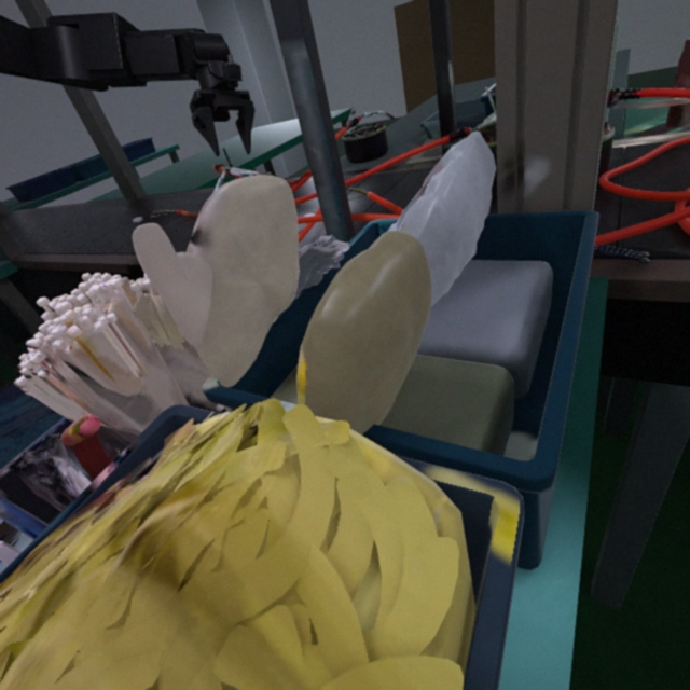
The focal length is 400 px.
[INFO] excess range of the dark red cylinder near (90, 451) relative to the spot at (73, 679) (millimeters): 133
[INFO] farther object (the spot at (209, 71) | the dark metal bar near (336, 223)): spot at (209, 71)
[INFO] depth reading for the spot at (73, 46) (millimeters): 771
[INFO] depth to the spot at (116, 173) (millimeters): 1421
[INFO] depth of the spot at (313, 588) (millimeters): 127
[INFO] the spot at (576, 276) vs the spot at (194, 527) depth delta (millimeters): 144
